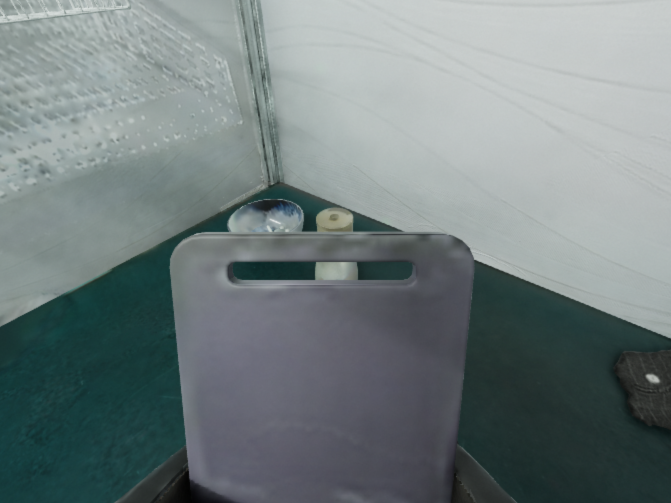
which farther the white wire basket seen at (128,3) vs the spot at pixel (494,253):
the spot at pixel (494,253)
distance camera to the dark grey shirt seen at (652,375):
37 centimeters
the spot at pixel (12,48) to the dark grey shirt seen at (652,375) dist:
80 centimeters
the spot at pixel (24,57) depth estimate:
42 centimeters
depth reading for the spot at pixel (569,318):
45 centimeters
